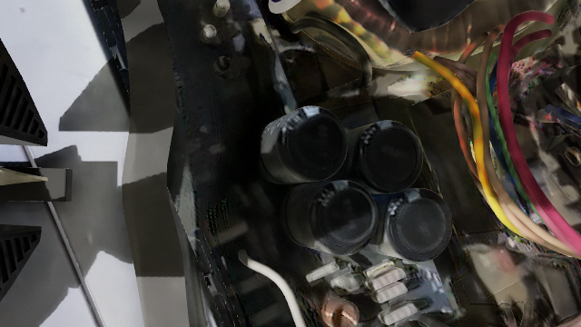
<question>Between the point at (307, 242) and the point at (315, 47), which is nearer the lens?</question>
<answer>The point at (307, 242)</answer>
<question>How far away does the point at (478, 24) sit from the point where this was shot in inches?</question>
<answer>11.3in</answer>
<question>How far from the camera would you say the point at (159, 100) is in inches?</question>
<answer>9.5in</answer>
